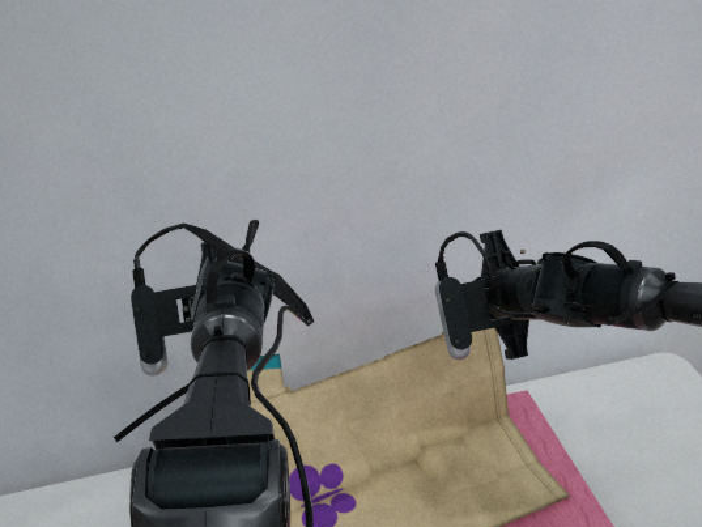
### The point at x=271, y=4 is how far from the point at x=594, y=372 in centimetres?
around 80.7 cm

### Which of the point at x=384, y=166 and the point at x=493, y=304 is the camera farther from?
the point at x=384, y=166

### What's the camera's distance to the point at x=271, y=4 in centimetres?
around 100.6 cm

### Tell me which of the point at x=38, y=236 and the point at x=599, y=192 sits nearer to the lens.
the point at x=38, y=236

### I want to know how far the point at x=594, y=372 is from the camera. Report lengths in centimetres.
around 146.7 cm

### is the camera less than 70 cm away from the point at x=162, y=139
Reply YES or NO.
NO

